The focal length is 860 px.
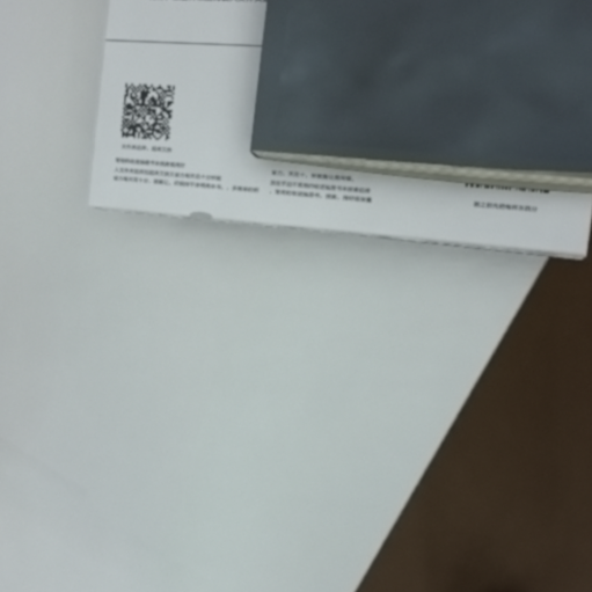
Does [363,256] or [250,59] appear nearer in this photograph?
[250,59]

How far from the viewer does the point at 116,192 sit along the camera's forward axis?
1.091 ft

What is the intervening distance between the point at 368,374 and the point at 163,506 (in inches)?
4.32

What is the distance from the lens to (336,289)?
14.25 inches

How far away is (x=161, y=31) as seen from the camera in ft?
1.08

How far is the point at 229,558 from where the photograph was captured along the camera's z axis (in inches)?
14.58

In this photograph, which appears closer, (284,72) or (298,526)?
(284,72)

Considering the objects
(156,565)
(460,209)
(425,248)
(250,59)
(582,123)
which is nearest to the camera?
(582,123)

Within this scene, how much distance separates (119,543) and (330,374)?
0.408ft

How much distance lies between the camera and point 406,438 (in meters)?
0.35

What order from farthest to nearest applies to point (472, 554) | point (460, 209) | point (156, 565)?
point (472, 554)
point (156, 565)
point (460, 209)

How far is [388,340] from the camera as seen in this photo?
0.35 m

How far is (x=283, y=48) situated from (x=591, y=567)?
0.87 meters

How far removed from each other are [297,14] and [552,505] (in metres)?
0.84

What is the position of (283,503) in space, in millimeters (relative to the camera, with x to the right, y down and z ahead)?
(-5, 88, 365)

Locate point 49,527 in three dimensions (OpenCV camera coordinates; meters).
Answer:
(-0.114, 0.107, 0.394)

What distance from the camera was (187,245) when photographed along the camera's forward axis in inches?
14.97

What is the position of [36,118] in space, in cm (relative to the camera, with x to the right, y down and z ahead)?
(-12.1, -8.2, 40.2)

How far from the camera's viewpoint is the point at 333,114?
0.977ft

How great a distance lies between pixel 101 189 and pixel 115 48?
54mm

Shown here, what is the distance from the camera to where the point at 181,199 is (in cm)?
32.6

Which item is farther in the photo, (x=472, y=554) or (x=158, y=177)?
(x=472, y=554)

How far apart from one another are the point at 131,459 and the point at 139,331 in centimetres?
5.7
